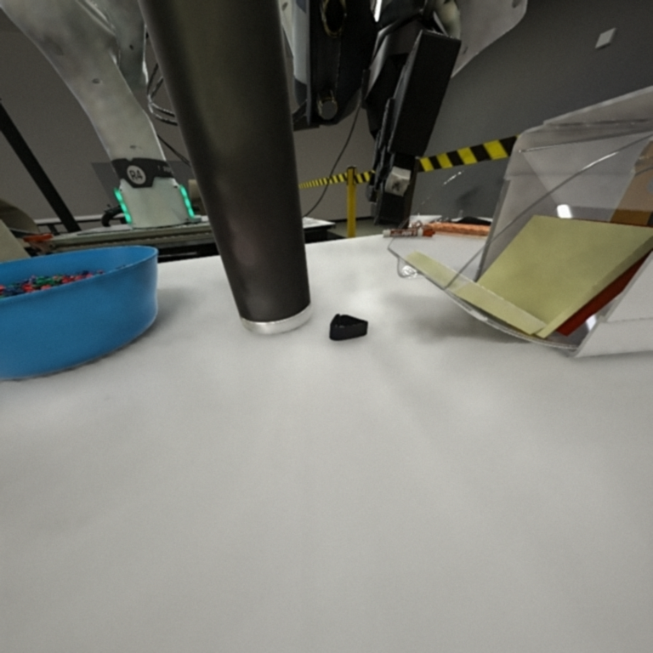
If I'm looking through this camera, how far away is the surface at (39,649) in cm?
6.1 centimeters from the camera.
Work out whether the black clip near (335,334) or the black water bottle near (229,139) is the more distant one.
The black clip, it's more distant.
So how far away from us is the surface at (354,273) in this picture in cm?
About 32.1 centimeters from the camera.
Tell me if the surface at (415,38) is nearer to the camera than 6.7 centimeters. Write 1 for yes and 0 for no.
0
Camera distance of the surface at (383,622) in cm?
Estimated at 6.2 centimeters.
